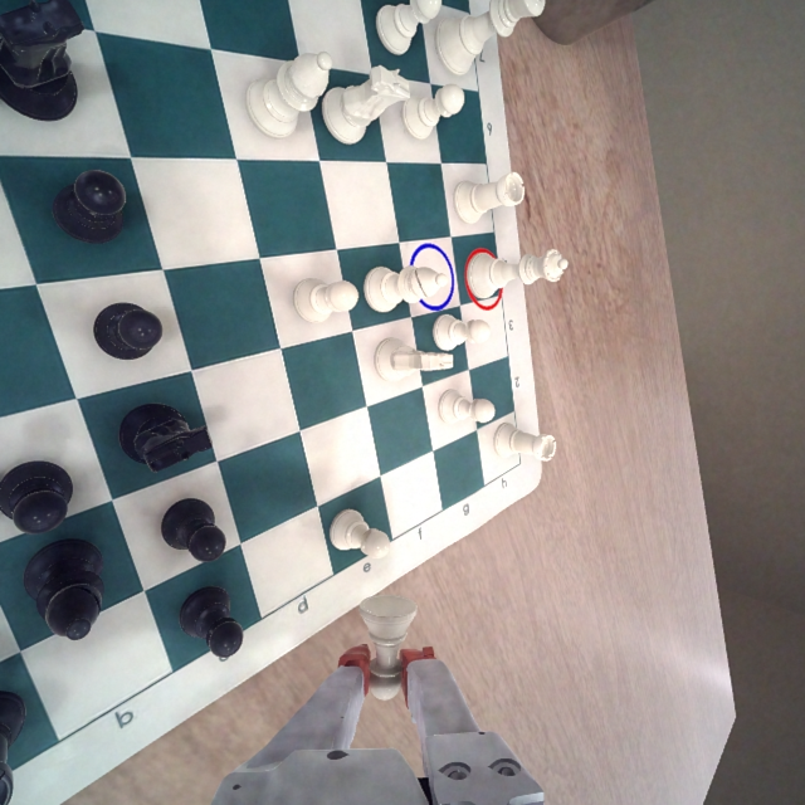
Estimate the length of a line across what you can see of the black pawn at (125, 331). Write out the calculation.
Real span ≈ 2.0 cm
Endpoints: (113, 356), (139, 305)
Apparent span = √((139 - 113)² + (356 - 305)²) = 57 px
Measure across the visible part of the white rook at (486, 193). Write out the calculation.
Real span ≈ 3.8 cm
Endpoints: (454, 207), (521, 178)
Apparent span = √((521 - 454)² + (207 - 178)²) = 73 px
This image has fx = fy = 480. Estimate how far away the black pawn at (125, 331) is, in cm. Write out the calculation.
Distance = focal length × real span / apparent span = 480 × 2.0 / 57 = 16.8 cm
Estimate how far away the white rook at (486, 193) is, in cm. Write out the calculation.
Distance = focal length × real span / apparent span = 480 × 3.8 / 73 = 25.0 cm
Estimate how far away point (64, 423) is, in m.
0.160
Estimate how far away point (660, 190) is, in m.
1.695
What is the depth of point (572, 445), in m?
0.375
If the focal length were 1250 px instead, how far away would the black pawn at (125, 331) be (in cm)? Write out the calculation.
Distance = focal length × real span / apparent span = 1250 × 2.0 / 57 = 43.9 cm
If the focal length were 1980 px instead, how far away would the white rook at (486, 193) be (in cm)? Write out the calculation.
Distance = focal length × real span / apparent span = 1980 × 3.8 / 73 = 103.1 cm
